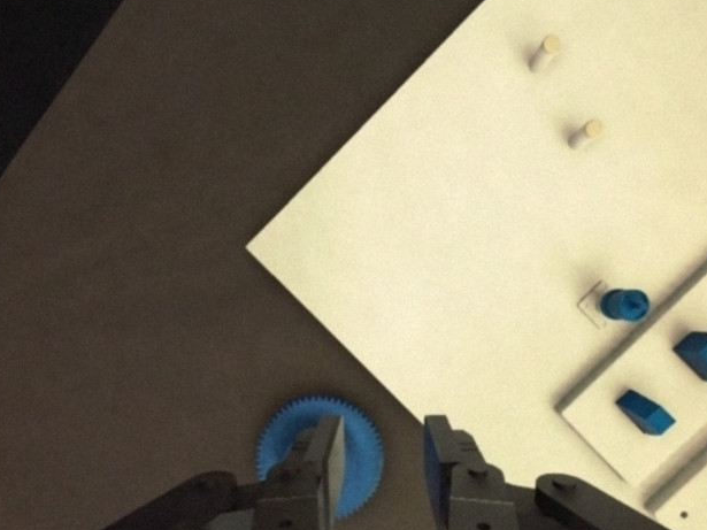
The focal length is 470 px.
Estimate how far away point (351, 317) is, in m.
0.23
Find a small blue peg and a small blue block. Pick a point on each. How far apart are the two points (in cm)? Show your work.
Small blue peg: at (634, 310), depth ≈ 19.9 cm
Small blue block: at (631, 402), depth ≈ 21.1 cm
Offset in the image plane ≈ 4.1 cm
Depth offset = 21.1 − 19.9 = 1.2 cm
Distance = √(offset in the image plane² + depth offset²) = √(4.1² + 1.2²) = 4.3 cm
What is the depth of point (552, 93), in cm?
21.8
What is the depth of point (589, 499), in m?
0.10
